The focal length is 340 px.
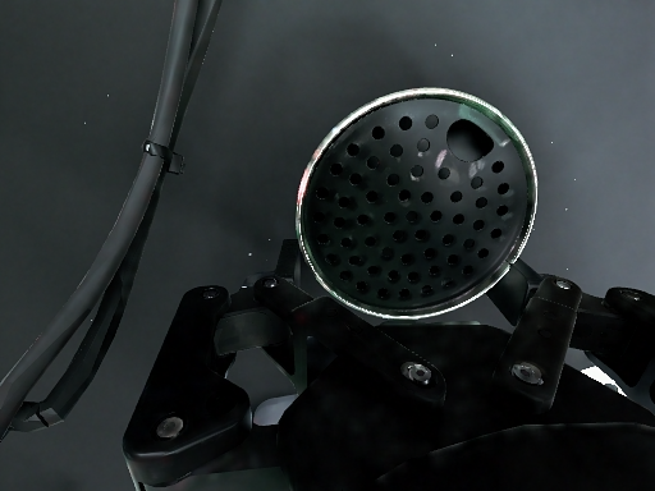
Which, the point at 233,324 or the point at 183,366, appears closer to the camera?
the point at 183,366

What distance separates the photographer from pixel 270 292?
108 millimetres

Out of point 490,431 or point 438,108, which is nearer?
point 490,431

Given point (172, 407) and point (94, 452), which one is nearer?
point (172, 407)

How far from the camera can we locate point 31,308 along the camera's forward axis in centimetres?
17.9

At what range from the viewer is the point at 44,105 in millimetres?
139

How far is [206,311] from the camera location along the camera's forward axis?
3.91 inches

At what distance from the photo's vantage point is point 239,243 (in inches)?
6.62

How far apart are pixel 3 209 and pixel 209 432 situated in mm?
164

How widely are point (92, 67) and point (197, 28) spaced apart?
7.6 centimetres

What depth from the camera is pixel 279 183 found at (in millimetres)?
157

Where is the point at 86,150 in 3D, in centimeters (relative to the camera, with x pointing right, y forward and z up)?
(-10.4, 14.7, 4.1)

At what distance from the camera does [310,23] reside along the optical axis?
13.1 centimetres

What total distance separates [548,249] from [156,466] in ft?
0.620

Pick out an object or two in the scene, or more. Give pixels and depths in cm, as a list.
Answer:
- round black container [334, 134]: 11.2 cm
- perforated black disc [376, 224]: 13.0 cm

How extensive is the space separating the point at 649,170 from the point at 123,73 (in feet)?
0.777

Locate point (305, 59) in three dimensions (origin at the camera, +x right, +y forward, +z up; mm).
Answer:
(-9, 136, 74)

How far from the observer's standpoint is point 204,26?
88 mm
